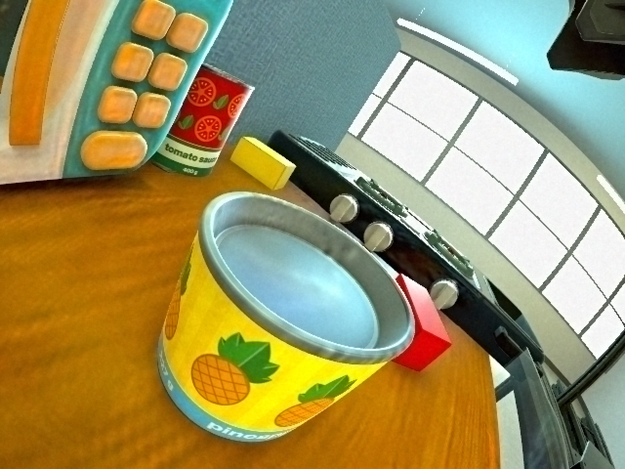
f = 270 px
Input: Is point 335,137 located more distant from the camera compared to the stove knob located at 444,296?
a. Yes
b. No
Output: a
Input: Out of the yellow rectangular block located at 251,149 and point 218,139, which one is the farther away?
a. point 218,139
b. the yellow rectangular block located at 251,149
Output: b
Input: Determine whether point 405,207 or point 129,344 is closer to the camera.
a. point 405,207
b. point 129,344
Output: b
